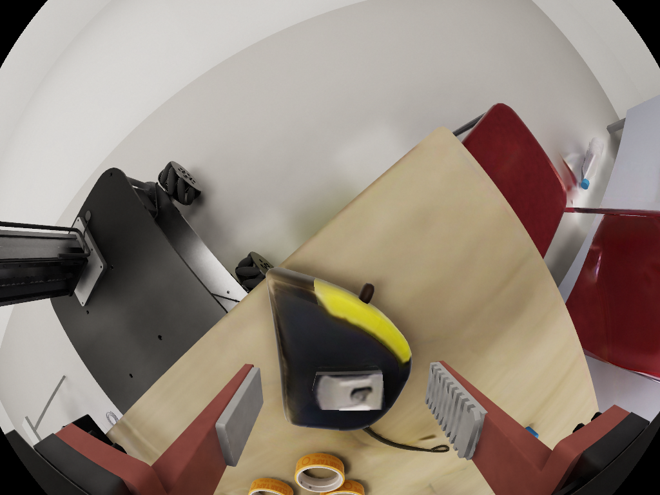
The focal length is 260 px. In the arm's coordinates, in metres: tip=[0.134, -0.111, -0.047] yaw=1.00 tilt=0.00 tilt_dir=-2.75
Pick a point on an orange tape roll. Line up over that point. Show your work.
Orange tape roll: at (263, 486)
Spot straight below the gripper: (345, 381)
Error right in the picture: about -0.055 m
Error up in the picture: about -0.120 m
Picture right, in the arm's axes = (cos(yaw), sin(yaw)) = (cos(1.00), sin(1.00)) = (0.540, 0.841)
Picture up, in the arm's axes = (-sin(yaw), cos(yaw)) = (-0.841, 0.540)
Move = error right * picture right + error up * picture up = -0.055 * (0.540, 0.841) + (-0.120) * (-0.841, 0.540) = (0.071, -0.111) m
New position = tip + move = (0.134, -0.111) + (0.071, -0.111) = (0.205, -0.222) m
Distance to move = sqrt(0.071^2 + (-0.111)^2) = 0.132 m
Lined up before the move (within 0.02 m)? 0.132 >= 0.02, so no
